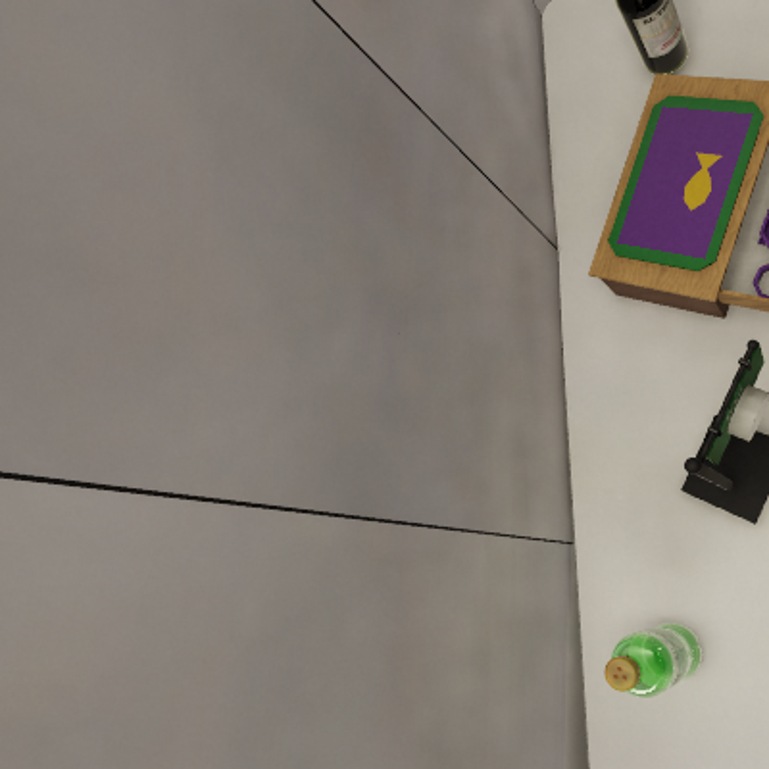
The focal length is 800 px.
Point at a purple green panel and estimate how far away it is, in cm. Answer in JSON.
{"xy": [687, 164], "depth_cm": 93.5}
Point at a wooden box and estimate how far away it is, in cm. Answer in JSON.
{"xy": [698, 295], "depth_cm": 90.3}
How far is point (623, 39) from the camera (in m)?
1.12
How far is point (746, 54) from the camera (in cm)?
103.4
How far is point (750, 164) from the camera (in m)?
0.90
